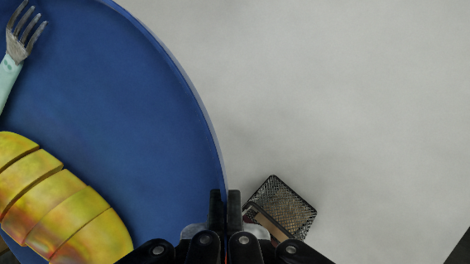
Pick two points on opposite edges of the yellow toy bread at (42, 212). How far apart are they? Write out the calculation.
Real size ≈ 6.3 cm
Edge pixels: (17, 243), (74, 175)
Size in pixels = √((74 − 17)² + (243 − 175)²) = 89 px
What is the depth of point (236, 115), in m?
0.350
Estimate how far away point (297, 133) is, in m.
0.325
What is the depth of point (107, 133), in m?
0.217
